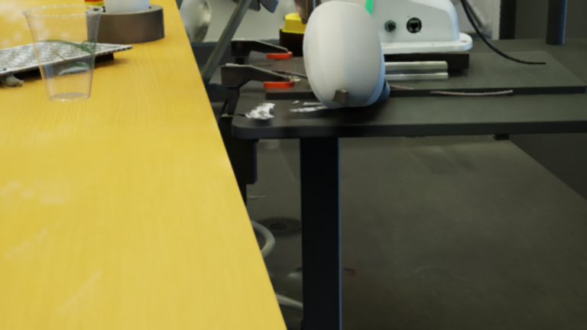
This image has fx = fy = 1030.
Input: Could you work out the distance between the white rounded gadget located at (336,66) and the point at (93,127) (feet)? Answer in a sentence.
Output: The white rounded gadget located at (336,66) and the point at (93,127) are 1.1 ft apart.
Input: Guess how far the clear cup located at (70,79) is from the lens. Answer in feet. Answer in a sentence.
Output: The clear cup located at (70,79) has a depth from the camera of 4.1 ft.
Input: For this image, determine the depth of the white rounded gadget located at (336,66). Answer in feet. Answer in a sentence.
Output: From the viewpoint of this photo, the white rounded gadget located at (336,66) is 4.2 ft away.
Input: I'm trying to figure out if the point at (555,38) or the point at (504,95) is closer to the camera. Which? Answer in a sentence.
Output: In the depth comparison of the point at (555,38) and the point at (504,95), the closer one is the point at (504,95).
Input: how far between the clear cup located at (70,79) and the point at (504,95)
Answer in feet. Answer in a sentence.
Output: Between the clear cup located at (70,79) and the point at (504,95), the distance is 2.0 ft.
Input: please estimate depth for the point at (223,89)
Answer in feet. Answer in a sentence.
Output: The camera is separated from the point at (223,89) by 8.5 ft.
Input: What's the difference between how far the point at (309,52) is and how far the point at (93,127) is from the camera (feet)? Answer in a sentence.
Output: The difference in camera distance, the point at (309,52) minus the point at (93,127), is 0.6 ft.
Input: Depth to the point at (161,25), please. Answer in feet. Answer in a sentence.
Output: In this image, the depth of the point at (161,25) is roughly 5.5 ft.
